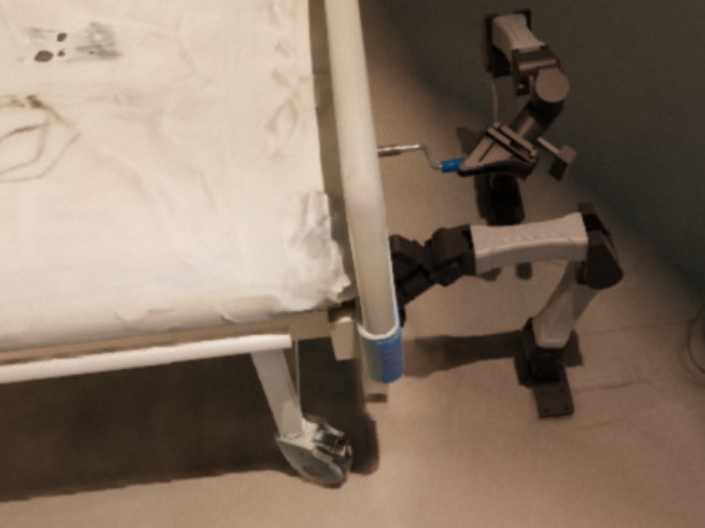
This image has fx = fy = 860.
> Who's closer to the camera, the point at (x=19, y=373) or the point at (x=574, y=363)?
The point at (x=19, y=373).
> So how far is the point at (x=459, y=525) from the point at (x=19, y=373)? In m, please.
Approximately 0.80 meters.
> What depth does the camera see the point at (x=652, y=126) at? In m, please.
Approximately 2.12 meters.
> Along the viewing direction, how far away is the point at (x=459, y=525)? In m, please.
Approximately 1.55 meters.
